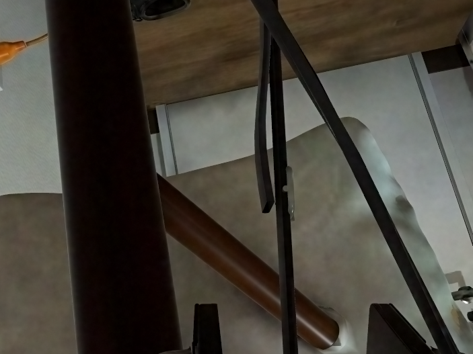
Looking at the image, how far left or right of the fingertips is the brown coat rack at (80, 2)?
1. left by 3.2 inches 2. right by 3.2 inches
1.
I need the approach-axis distance from the fingertips to the spot at (93, 32).
1. 12.4 inches 2. 7.5 inches 3. 2.7 inches 4. 4.5 inches
3.
Are my fingertips within 13 inches of the spot at (356, 224)?
1. Yes 2. No
1.
camera to the spot at (279, 166) distance pls
1. 6.7 inches 2. 3.9 inches
1.
